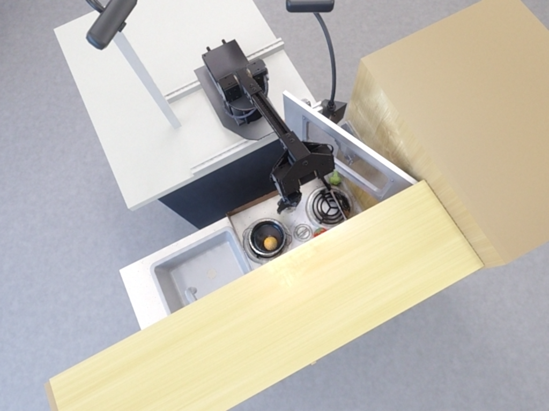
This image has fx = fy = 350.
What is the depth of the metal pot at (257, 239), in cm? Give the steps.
Actual size ≈ 9.7 cm
Edges: (254, 249), (280, 224)
Apparent size = √((280 - 254)² + (249 - 224)²) = 36 px
Depth = focal length × actual size / apparent size = 350 × 9.7 / 36 = 94.3 cm
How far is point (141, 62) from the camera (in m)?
0.624
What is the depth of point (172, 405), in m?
0.520
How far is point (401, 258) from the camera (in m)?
0.556
